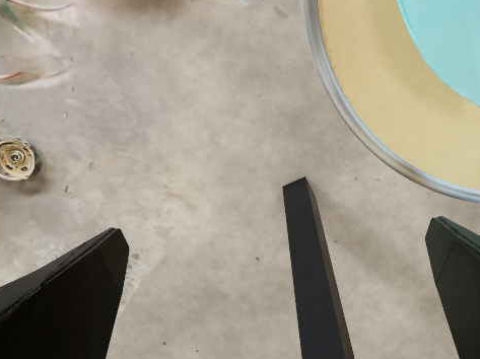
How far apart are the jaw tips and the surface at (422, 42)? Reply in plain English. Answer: From the end effector fingertips to the surface at (422, 42) it is 23.6 centimeters.
